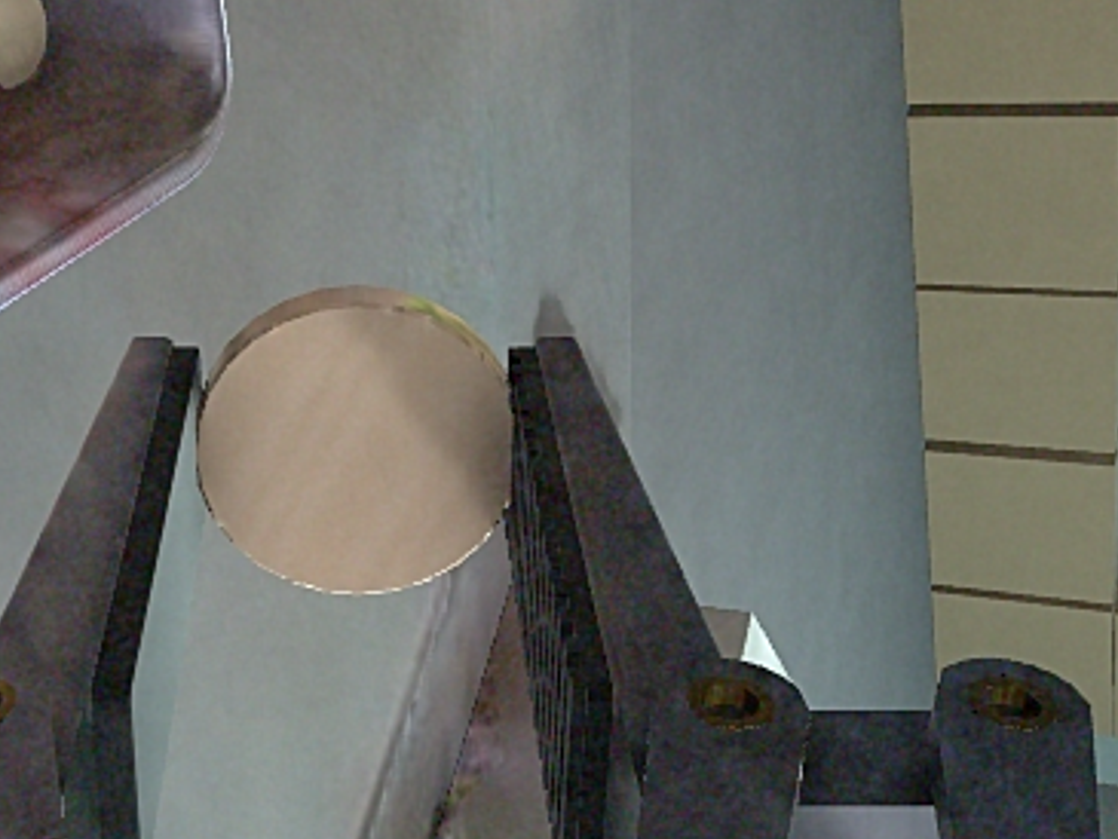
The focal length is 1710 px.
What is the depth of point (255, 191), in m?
1.818
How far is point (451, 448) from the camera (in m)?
0.180
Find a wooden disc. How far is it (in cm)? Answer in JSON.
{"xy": [366, 411], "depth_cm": 17.9}
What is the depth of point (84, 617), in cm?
13.6
